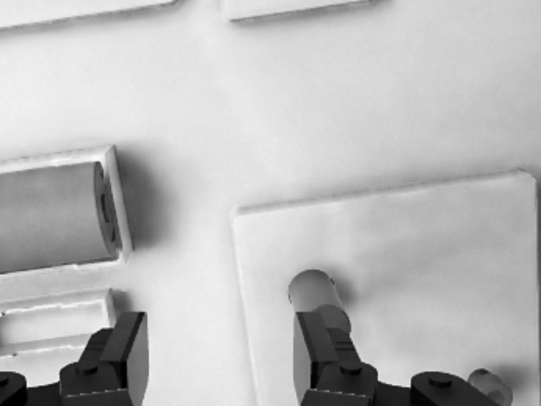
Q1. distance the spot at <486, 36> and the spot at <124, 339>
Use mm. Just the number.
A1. 164

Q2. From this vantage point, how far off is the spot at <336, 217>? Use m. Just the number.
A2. 0.253

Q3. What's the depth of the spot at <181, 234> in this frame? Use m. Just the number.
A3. 0.264

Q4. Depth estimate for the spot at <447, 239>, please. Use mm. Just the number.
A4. 257

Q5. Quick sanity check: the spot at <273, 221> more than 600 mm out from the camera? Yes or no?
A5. no

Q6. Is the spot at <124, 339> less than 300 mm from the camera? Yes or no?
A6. yes

